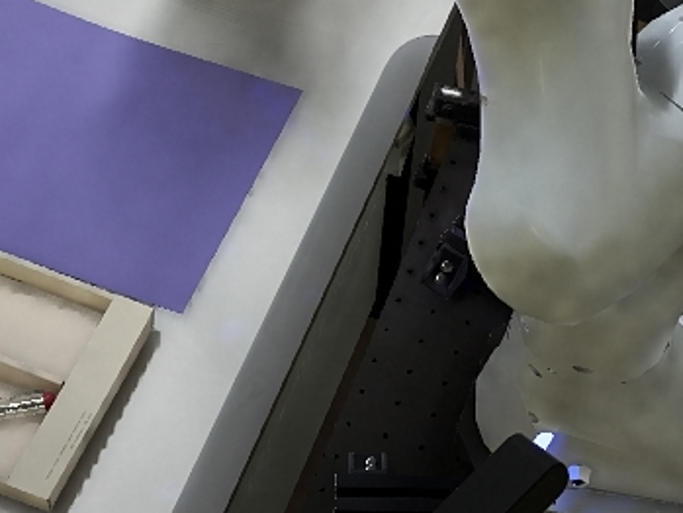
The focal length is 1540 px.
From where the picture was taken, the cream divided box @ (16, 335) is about 1.27 m away.
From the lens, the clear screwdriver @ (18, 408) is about 1.22 m away.
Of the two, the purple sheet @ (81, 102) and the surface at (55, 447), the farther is the purple sheet @ (81, 102).
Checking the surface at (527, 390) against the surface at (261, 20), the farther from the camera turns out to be the surface at (261, 20).
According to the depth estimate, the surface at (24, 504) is 1.20 m from the camera.
